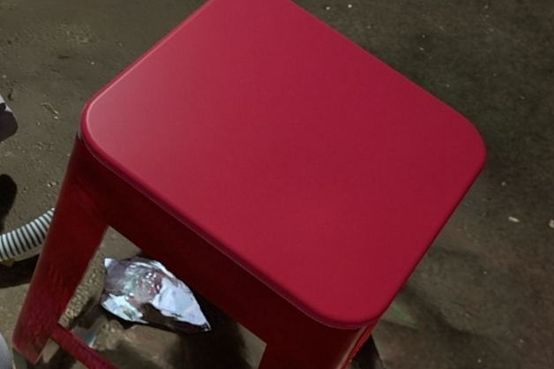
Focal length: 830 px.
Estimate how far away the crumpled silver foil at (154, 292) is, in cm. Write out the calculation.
Physical size ≈ 14.0 cm
Edges: (104, 281), (196, 302)
Apparent size = sqrt((196 - 104)^2 + (302 - 281)^2) = 94 px
Depth = focal length * physical size / apparent size = 830 * 14.0 / 94 = 123.6 cm
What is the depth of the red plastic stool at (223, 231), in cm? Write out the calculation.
Physical size ≈ 32.5 cm
Edges: (76, 131), (371, 333)
Apparent size = sqrt((371 - 76)^2 + (333 - 131)^2) = 358 px
Depth = focal length * physical size / apparent size = 830 * 32.5 / 358 = 75.3 cm
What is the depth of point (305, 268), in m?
0.75
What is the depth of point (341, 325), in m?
0.73
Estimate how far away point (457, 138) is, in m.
0.87
